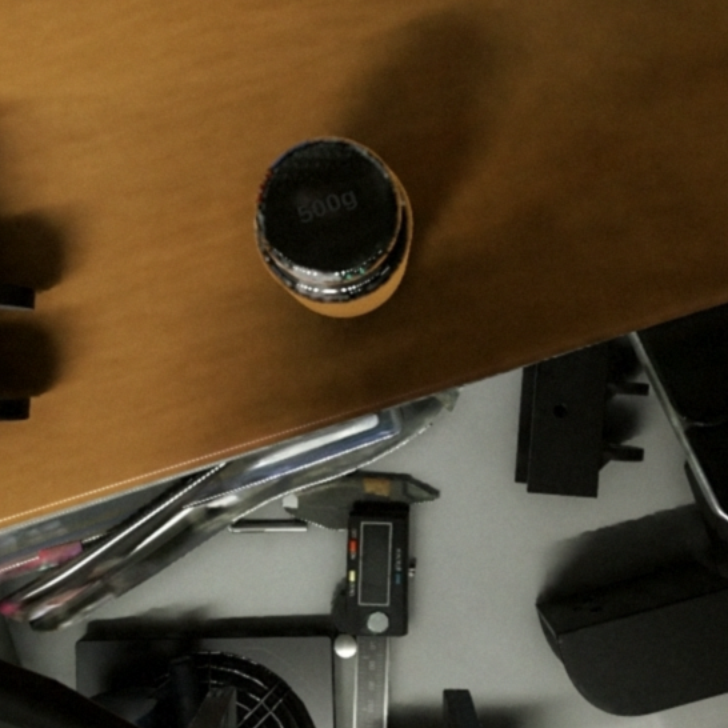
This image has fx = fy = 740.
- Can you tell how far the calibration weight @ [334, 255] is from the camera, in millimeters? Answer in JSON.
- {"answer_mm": 159}
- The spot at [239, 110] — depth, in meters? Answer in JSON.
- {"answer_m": 0.221}
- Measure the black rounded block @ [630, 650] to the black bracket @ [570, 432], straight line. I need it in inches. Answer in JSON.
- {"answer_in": 3.8}
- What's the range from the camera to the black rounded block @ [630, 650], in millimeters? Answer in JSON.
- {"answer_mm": 319}
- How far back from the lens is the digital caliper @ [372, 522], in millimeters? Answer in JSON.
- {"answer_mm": 354}
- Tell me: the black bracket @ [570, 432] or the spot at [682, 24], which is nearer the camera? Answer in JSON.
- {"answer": "spot at [682, 24]"}
